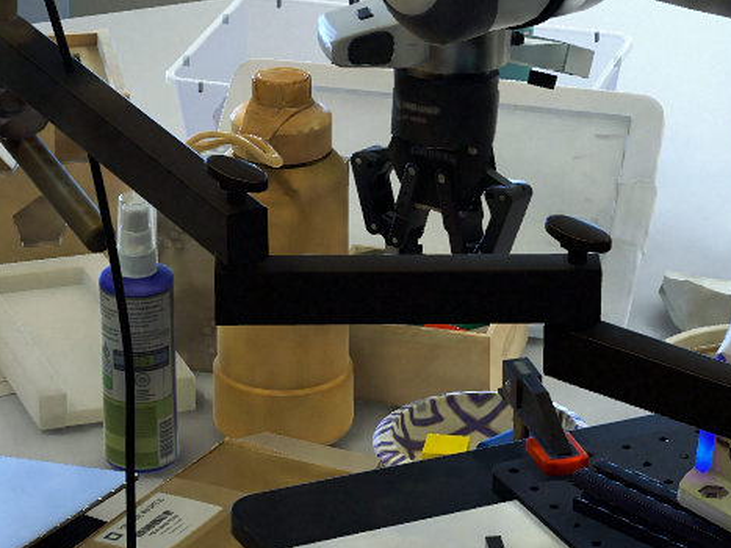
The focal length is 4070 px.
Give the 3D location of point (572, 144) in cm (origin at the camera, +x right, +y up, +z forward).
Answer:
(15.3, 9.6, 301.0)

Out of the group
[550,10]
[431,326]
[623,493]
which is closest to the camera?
[623,493]

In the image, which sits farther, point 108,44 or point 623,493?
point 108,44

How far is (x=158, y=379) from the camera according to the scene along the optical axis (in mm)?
2720

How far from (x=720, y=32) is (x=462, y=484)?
46.56 inches

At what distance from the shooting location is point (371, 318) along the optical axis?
177.0 centimetres

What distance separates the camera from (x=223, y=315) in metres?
1.77

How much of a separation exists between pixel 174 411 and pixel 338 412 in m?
0.12

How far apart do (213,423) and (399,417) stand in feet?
0.50

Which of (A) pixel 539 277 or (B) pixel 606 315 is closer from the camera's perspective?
(A) pixel 539 277

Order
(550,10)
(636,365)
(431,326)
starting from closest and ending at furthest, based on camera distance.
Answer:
1. (636,365)
2. (550,10)
3. (431,326)

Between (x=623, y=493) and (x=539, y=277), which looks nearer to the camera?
(x=539, y=277)

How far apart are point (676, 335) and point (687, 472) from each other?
0.41m

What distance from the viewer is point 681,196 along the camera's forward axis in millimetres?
3187

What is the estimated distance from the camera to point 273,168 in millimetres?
2697

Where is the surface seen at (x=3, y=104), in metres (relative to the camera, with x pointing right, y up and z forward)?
(-0.173, 0.081, 1.948)

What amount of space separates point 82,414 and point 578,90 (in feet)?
1.56

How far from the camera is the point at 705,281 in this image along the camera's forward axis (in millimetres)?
2961

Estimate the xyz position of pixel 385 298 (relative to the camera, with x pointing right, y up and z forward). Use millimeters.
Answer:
(9, -11, 1766)

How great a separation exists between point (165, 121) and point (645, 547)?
3.601ft

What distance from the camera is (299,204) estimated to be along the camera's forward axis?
2697 mm

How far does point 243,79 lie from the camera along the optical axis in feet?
10.09

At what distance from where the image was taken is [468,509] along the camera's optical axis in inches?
93.82
